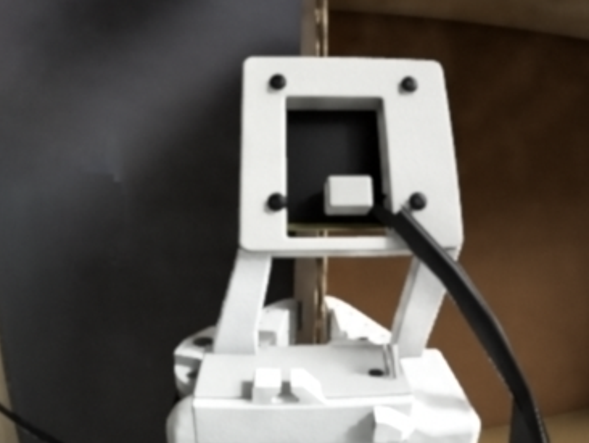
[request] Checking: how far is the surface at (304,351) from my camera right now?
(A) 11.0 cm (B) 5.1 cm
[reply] (A) 11.0 cm
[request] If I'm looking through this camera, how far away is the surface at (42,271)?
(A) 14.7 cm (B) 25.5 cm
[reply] (B) 25.5 cm
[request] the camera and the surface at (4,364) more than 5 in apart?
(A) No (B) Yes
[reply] (B) Yes
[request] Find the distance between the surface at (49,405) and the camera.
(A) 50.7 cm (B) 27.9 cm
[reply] (B) 27.9 cm
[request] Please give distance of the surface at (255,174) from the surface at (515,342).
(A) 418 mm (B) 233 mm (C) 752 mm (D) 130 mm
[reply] (B) 233 mm
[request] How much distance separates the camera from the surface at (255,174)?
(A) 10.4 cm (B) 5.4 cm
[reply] (A) 10.4 cm
